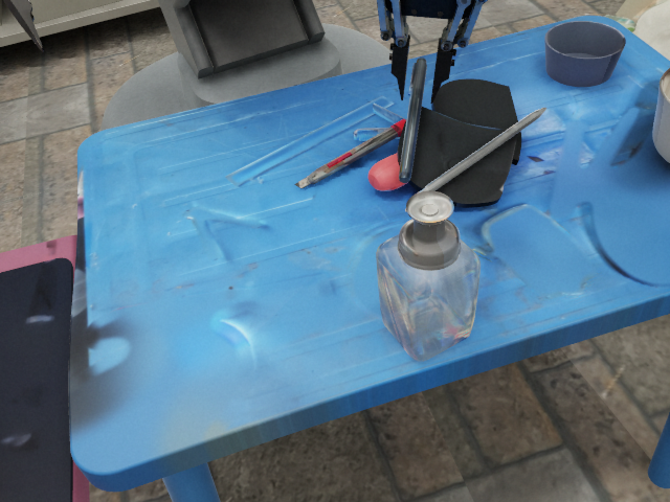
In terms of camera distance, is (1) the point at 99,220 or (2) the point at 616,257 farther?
(1) the point at 99,220

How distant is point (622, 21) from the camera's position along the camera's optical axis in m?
1.274

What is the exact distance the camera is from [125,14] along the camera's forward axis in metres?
1.789

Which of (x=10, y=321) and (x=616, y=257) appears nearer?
(x=616, y=257)

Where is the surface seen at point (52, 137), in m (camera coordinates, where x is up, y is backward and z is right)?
(0.268, -1.559, -0.667)

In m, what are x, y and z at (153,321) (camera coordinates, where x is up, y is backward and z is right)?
(-0.055, -0.516, -0.142)

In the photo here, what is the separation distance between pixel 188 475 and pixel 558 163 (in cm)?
42.0

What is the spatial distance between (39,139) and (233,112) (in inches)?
40.77

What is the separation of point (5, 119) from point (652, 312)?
1.593 meters

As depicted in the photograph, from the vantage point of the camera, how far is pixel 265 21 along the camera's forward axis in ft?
3.313

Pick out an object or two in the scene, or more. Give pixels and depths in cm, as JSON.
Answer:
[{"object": "slender silver-grey rod", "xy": [503, 138], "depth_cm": 58.9}, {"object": "small dark grey container", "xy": [594, 53], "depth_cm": 72.4}, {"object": "coral-pink tool handle", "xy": [382, 174], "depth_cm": 58.2}, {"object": "transparent grey pen", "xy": [408, 143], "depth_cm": 57.8}, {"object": "clear dispenser bottle", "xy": [449, 306], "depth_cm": 43.3}]

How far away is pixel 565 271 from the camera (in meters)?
0.515

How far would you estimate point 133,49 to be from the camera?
1831 millimetres

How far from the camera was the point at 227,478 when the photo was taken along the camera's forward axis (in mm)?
919

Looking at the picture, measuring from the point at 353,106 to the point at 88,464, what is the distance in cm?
43.8

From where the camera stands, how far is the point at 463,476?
892 millimetres

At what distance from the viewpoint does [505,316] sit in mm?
489

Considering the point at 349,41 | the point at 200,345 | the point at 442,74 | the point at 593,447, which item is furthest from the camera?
the point at 349,41
